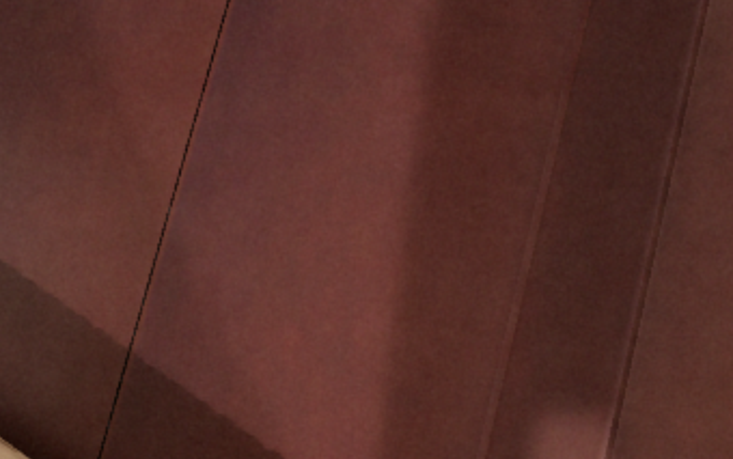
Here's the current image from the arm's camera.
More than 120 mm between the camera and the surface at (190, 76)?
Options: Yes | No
Yes

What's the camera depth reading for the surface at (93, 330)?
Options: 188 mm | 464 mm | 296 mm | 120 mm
188 mm

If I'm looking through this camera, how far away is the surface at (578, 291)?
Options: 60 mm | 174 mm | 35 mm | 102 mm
174 mm

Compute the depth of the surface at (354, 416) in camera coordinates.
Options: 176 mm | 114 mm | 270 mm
176 mm

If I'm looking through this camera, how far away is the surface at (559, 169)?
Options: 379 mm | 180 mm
180 mm

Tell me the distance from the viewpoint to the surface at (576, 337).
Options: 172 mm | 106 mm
172 mm

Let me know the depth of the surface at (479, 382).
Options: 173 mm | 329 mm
173 mm

